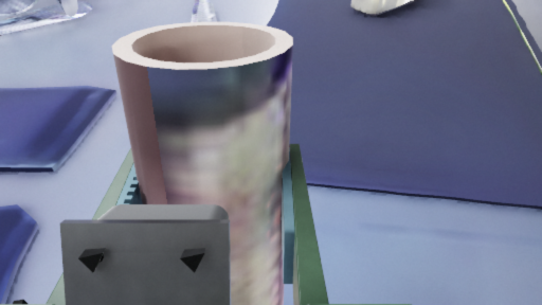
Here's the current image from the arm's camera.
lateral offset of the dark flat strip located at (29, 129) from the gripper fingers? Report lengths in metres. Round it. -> Around 0.20 m to the left.
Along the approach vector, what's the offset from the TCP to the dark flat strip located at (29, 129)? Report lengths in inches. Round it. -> About 9 in along the axis.
